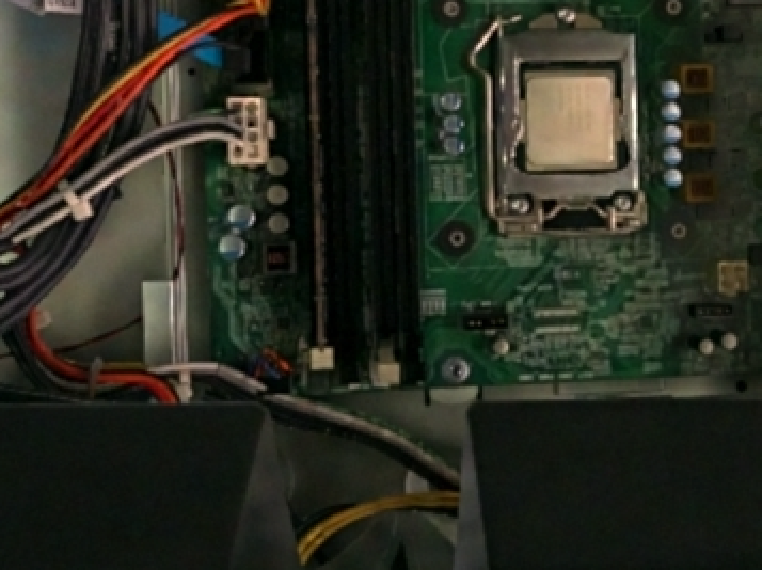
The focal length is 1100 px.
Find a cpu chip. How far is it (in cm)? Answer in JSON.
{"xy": [570, 101], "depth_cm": 35.9}
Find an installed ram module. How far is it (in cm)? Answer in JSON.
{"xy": [319, 255], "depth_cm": 32.4}
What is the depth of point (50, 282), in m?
0.29
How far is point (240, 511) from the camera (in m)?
0.04
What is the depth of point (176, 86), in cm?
35.9
